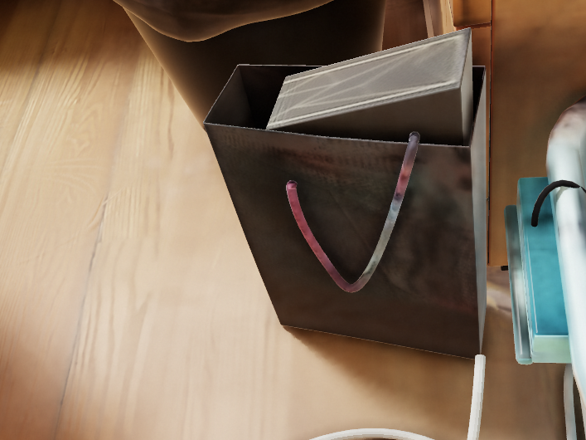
### How far from the camera would you say the black gift bag at column 397, row 270 is (centimeters)?
49.3 cm.

### Work out whether the surface at column 229, row 417 or the surface at column 326, row 222 is the more distant one.
The surface at column 229, row 417 is more distant.

### The surface at column 498, row 342 is how far from the camera (centimeters)?
Maybe 55.9 cm.

### Find the distance between the surface at column 343, row 424 and the camera. Give it in centimeters.
Around 54.2 cm.

### Which is closer to the camera if you compare the surface at column 263, row 72 and the surface at column 135, row 181?
The surface at column 263, row 72 is closest.

### Find the depth of the surface at column 179, row 384. Give it in centimeters.
About 58.5 cm.

### Checking: how far is the black gift bag at column 397, row 270 from the surface at column 326, row 222 (centimeters)?
Approximately 5.7 cm.

### how far is it the surface at column 135, row 181 to the surface at column 263, row 72
Give it in centimeters.
About 30.2 cm, straight-line.

